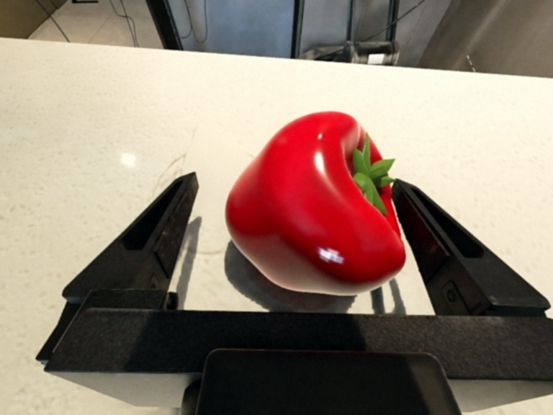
**Question:** Give me the depth of pixel column 405, row 78. Tell me briefly.
**Answer:** Somewhere near 0.214 meters.

**Question:** What distance separates pixel column 317, row 34 from pixel column 440, row 34? Tell me briefly.
**Answer:** 0.589 meters

**Question:** If I'm looking through this camera, how far away is pixel column 21, row 333? Tell me briefly.
**Answer:** Maybe 0.117 meters.

